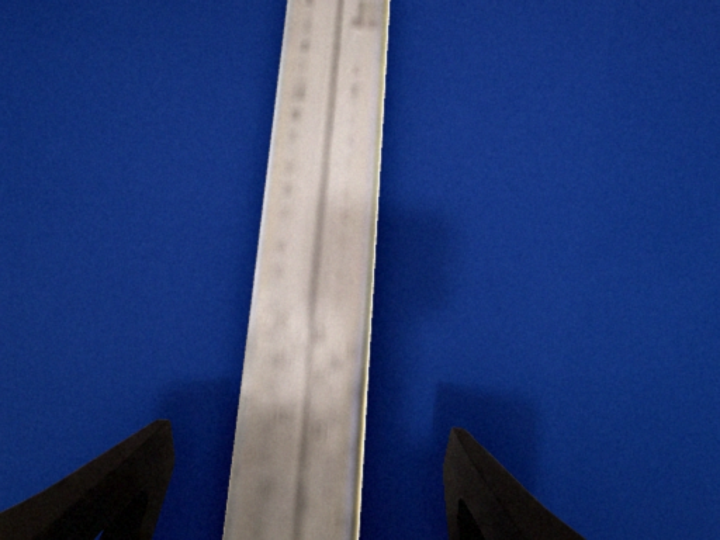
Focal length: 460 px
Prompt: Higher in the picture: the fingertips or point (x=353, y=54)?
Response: point (x=353, y=54)

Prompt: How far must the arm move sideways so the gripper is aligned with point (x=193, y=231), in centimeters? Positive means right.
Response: -4.4

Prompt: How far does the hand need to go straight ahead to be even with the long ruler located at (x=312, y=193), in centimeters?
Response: 6.6

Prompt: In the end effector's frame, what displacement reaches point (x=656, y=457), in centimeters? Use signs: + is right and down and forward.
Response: [+10.4, +3.1, +2.6]

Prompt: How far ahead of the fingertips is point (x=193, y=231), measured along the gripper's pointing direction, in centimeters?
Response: 6.3

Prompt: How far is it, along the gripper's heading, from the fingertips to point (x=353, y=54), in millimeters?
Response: 100

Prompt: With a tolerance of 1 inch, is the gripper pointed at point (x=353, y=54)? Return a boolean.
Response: false

